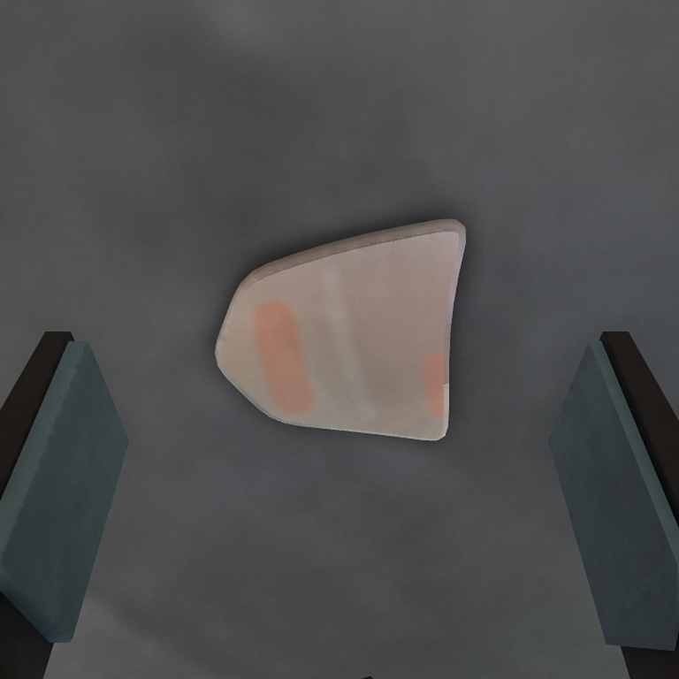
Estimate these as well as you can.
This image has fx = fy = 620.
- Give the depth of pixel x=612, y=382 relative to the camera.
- 9.5 cm
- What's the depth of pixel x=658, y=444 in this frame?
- 8.6 cm
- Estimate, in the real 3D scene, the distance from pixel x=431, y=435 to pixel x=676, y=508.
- 8.8 cm
